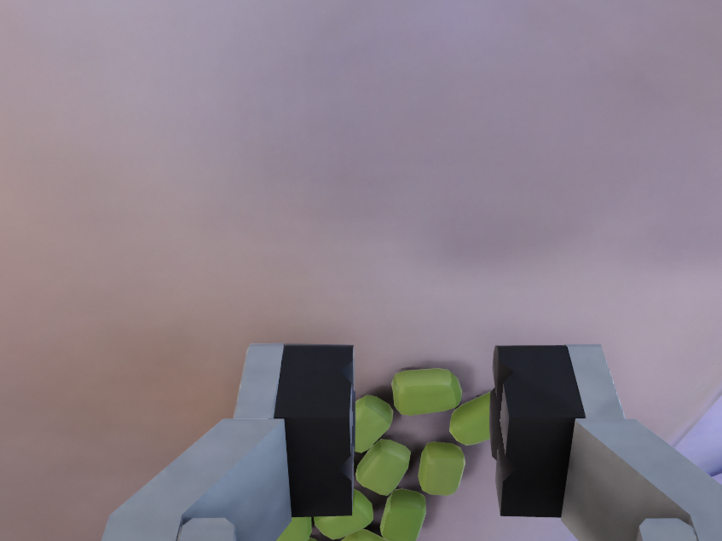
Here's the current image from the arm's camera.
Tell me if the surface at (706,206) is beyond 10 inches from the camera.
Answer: no
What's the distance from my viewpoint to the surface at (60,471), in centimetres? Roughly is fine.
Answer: 19 centimetres
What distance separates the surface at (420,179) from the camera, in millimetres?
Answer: 149 millimetres
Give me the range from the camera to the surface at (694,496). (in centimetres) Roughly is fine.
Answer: 10 centimetres
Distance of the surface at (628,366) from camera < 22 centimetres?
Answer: yes
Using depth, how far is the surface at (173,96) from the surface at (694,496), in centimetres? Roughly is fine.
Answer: 9 centimetres
